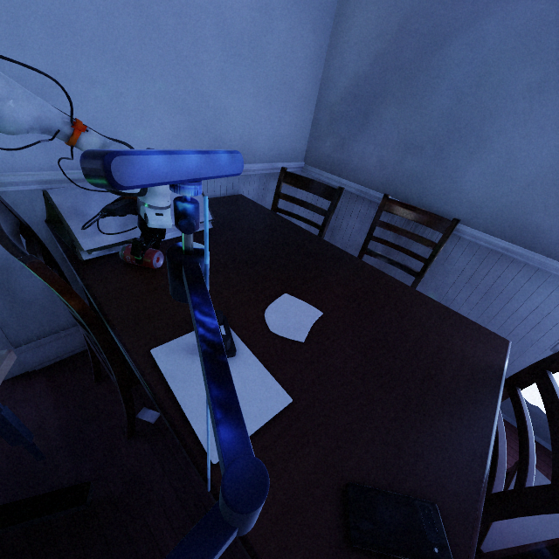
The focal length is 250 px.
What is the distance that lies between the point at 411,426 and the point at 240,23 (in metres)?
1.67

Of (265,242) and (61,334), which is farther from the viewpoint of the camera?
(61,334)

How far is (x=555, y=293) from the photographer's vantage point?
1211mm

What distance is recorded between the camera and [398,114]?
4.656 feet

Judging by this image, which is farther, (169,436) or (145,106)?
(169,436)

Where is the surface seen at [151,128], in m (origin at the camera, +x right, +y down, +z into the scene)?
(-0.562, -0.662, 1.119)

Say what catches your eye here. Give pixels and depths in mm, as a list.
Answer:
- phone (417, 526): 425 mm
- flat white sheet (289, 318): 789 mm
- wooden chair (99, 342): 737 mm

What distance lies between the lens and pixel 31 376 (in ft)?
4.09

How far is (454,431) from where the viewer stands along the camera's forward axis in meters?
0.59

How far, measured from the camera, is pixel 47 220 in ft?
3.11

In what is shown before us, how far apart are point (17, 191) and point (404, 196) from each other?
1.81 m

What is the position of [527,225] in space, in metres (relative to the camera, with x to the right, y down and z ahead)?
(1.176, -0.254, 1.205)

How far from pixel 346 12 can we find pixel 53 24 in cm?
144.4

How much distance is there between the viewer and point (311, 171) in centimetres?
189.7

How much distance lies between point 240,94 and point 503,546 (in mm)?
1967

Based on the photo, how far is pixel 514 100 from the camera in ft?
3.64

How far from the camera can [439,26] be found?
119.4 cm

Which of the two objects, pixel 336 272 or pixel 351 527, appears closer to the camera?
pixel 351 527
